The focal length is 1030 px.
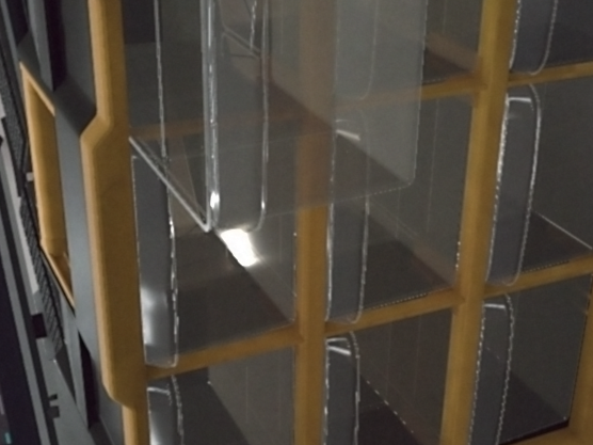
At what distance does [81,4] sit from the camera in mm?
419

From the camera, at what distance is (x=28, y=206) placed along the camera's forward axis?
1844 mm

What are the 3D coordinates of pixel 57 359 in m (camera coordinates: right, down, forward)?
(-0.142, 0.081, 0.614)

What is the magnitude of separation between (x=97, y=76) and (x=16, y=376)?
5.429 ft

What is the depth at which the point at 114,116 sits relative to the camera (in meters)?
0.41

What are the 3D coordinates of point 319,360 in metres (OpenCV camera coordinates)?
(0.012, 0.070, 0.518)

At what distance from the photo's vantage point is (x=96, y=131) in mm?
416

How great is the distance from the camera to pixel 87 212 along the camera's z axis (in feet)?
1.44

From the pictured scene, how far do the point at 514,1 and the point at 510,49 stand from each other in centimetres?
2.3

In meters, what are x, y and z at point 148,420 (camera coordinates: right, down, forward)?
(-0.070, 0.094, 0.487)

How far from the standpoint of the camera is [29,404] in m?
1.96

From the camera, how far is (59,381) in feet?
2.01

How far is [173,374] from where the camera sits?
1.592 ft

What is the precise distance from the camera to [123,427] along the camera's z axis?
1.643ft
